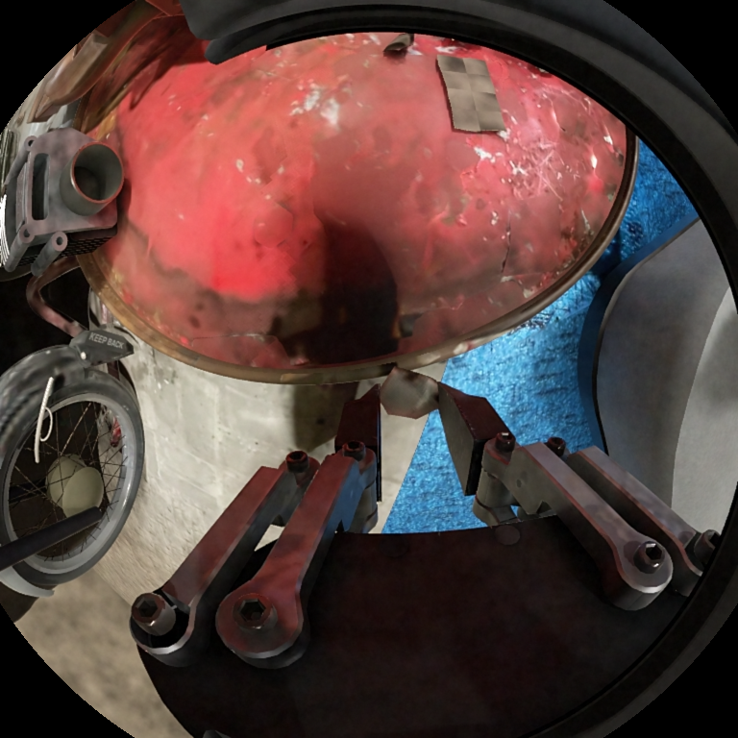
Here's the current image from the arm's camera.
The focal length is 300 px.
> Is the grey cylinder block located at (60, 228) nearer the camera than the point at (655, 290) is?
yes
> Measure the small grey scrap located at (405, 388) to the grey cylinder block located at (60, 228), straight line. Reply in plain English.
The small grey scrap located at (405, 388) and the grey cylinder block located at (60, 228) are 264 millimetres apart.
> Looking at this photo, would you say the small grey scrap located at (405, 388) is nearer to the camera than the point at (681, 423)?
yes
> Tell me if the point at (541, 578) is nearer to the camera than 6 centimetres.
yes
